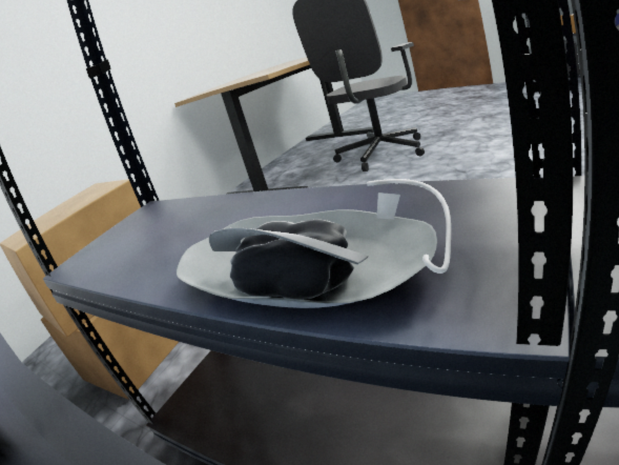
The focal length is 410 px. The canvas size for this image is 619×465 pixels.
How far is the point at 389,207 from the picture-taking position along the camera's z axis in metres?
0.40

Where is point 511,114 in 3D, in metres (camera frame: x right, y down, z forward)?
(0.115, -0.069, 0.206)

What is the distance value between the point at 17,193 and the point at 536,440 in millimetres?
963

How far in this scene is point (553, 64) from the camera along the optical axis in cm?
17.9

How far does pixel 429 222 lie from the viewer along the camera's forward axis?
0.50 m

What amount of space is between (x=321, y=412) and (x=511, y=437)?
1.899 ft

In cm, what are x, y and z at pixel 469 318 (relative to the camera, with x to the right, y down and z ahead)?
(13.8, 7.4, 32.8)

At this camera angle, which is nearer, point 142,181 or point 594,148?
point 594,148

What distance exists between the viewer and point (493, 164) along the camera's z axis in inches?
79.64

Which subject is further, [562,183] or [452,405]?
[452,405]

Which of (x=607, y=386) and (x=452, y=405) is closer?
(x=607, y=386)

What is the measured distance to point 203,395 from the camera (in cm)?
100.1

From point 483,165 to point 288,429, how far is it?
1763 millimetres

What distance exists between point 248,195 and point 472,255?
49.3 centimetres

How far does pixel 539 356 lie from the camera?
0.869 ft

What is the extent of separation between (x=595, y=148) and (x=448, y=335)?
0.20 m

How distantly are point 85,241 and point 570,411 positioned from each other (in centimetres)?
120.5

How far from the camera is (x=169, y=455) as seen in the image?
3.074 ft

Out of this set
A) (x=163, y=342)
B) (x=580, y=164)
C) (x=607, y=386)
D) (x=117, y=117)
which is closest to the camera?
(x=607, y=386)

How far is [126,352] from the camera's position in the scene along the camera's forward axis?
1185 millimetres

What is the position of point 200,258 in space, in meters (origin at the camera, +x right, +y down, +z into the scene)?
(-0.149, 0.035, 0.537)

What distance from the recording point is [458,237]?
1.465ft

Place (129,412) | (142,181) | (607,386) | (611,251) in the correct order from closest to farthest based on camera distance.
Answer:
(611,251) < (607,386) < (142,181) < (129,412)
